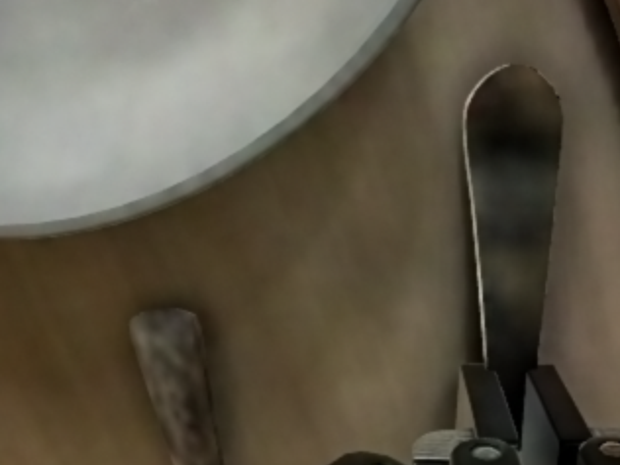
Find the distance between the spot at x=93, y=312 and the spoon near x=169, y=330.
=> Estimated: 20 millimetres.
How far is the spoon near x=169, y=330 from me, looking through this camera?
=> Estimated at 167 millimetres.
Estimate, in the real 3D scene, the distance from the spot at x=546, y=267 to the spot at x=571, y=348.
=> I'd say 25 millimetres.
what is distance between the spot at x=28, y=242 and the spot at x=603, y=175
=> Best guess: 129 millimetres.
Camera-to-spot at x=28, y=242 range?
=> Depth: 169 millimetres.
Between the spot at x=520, y=173 and the spot at x=250, y=57, how far is it?
=> Estimated: 63 millimetres.
How far away from the viewer does the spot at x=546, y=267 sit?
=> Roughly 154 millimetres.
Depth to the spot at x=571, y=348, please.
=> About 167 millimetres from the camera.
